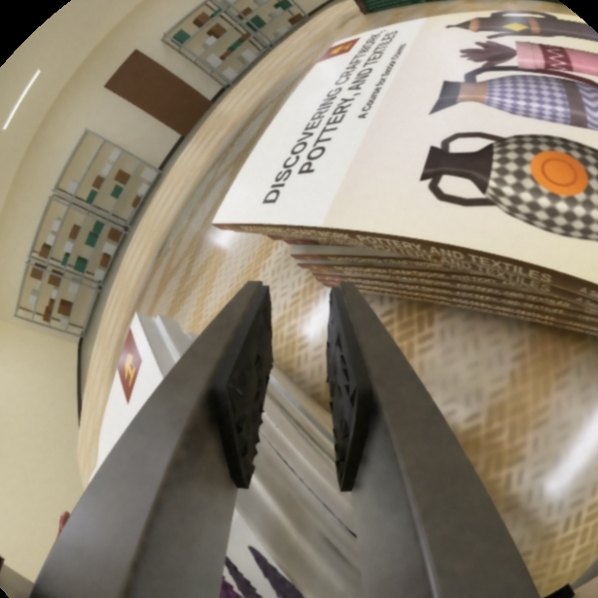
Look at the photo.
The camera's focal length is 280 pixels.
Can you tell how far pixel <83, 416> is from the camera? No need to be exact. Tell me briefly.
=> The depth is 0.72 m.
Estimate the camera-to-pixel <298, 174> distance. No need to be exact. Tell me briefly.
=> Its depth is about 0.12 m.
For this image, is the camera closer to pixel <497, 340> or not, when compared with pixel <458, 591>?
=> no
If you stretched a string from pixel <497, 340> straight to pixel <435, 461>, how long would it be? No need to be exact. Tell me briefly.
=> Somewhere around 0.16 m.
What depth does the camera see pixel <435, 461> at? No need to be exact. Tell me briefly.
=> Looks like 0.02 m.
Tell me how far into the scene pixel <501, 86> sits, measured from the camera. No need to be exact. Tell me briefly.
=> 0.07 m, roughly.
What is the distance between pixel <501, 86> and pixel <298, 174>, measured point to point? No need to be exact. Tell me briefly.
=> Estimated: 0.10 m.
